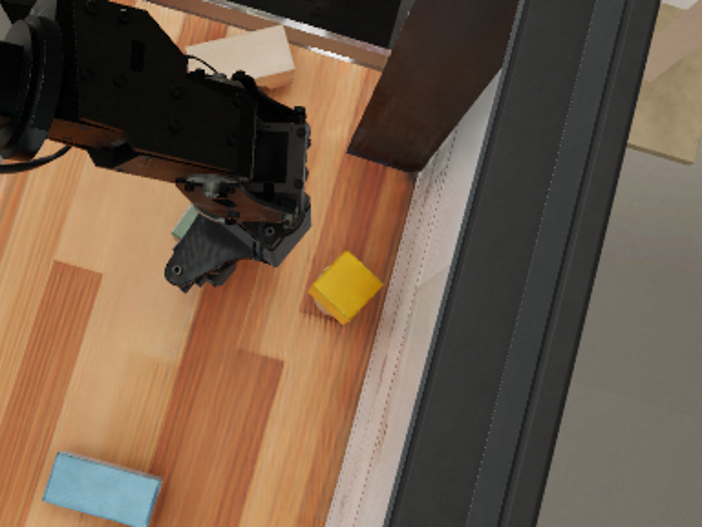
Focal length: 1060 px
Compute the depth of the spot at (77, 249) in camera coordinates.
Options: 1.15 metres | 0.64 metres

0.64 metres

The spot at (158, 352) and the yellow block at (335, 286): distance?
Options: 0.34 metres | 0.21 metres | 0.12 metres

0.12 metres

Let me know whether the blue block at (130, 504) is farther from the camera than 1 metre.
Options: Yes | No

No

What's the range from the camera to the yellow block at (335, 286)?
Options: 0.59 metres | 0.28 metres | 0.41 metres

0.59 metres

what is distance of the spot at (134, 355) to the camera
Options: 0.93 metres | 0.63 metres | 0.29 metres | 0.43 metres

0.63 metres

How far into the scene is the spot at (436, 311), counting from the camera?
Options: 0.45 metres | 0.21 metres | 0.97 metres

0.45 metres

